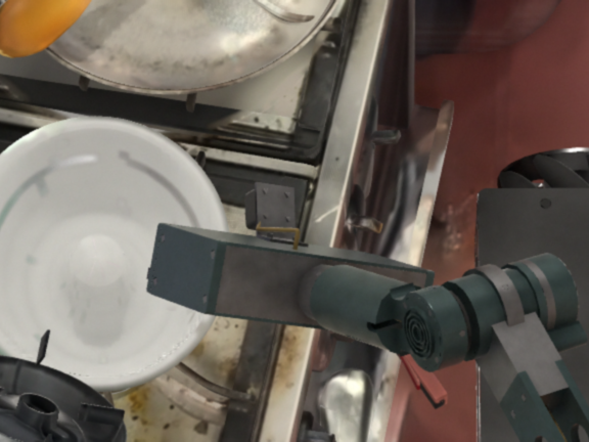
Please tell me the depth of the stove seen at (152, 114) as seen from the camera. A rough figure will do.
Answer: approximately 1.9 m
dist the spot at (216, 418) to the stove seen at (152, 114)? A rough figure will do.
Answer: approximately 0.2 m
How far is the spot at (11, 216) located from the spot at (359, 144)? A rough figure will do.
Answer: approximately 0.3 m
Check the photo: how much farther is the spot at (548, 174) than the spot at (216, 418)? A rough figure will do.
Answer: approximately 0.7 m
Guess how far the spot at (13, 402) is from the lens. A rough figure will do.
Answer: approximately 1.6 m
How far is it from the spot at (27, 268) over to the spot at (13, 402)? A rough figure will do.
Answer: approximately 0.2 m
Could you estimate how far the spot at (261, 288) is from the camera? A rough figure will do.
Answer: approximately 1.6 m
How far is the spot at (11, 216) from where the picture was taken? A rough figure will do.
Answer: approximately 1.8 m
